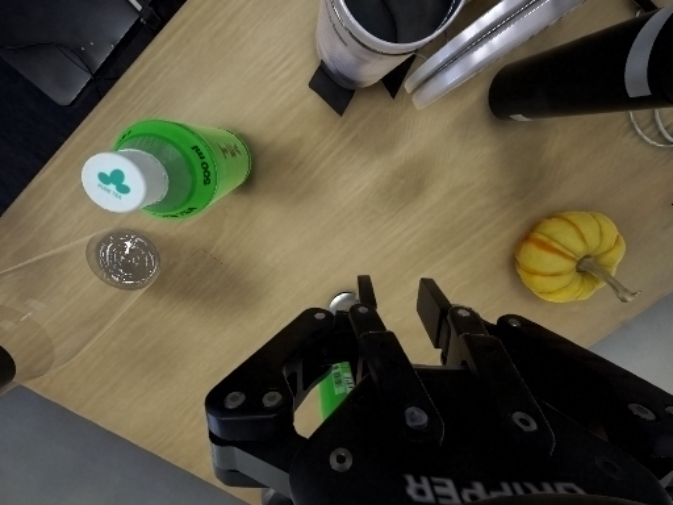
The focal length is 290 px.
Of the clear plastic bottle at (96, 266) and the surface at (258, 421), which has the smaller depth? Pretty sure it's the surface at (258, 421).
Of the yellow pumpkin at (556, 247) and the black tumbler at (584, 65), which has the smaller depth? Pretty sure it's the black tumbler.
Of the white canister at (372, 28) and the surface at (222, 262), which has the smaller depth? Pretty sure it's the white canister at (372, 28).
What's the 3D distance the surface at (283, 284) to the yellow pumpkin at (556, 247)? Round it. Estimated: 14in.
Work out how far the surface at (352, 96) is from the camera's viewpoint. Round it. That's 13in.
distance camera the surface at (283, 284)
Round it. 16in or so.
